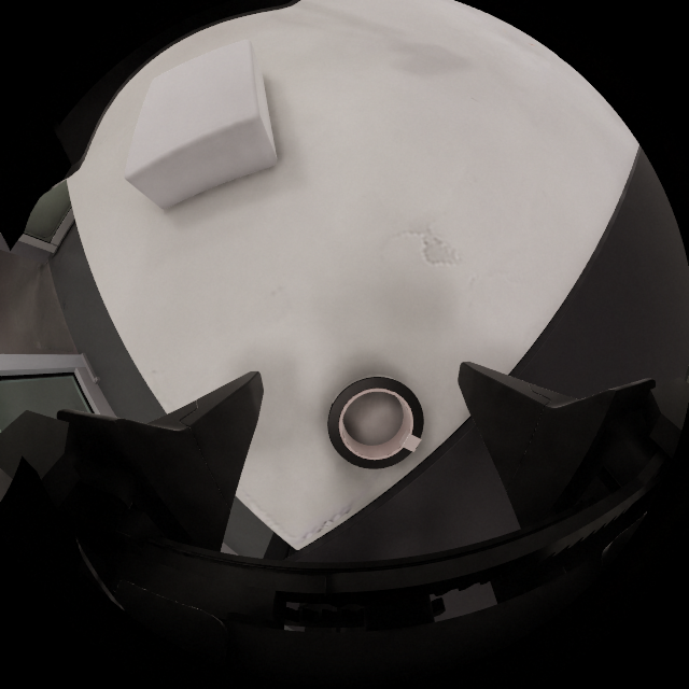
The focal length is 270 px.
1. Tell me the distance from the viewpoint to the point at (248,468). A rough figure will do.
16 centimeters
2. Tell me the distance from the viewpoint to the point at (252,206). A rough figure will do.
17 centimeters
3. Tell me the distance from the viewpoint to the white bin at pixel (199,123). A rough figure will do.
12 centimeters
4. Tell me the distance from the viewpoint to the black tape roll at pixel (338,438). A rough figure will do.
14 centimeters
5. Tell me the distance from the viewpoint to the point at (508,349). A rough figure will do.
16 centimeters
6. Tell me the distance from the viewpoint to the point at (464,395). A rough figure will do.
11 centimeters
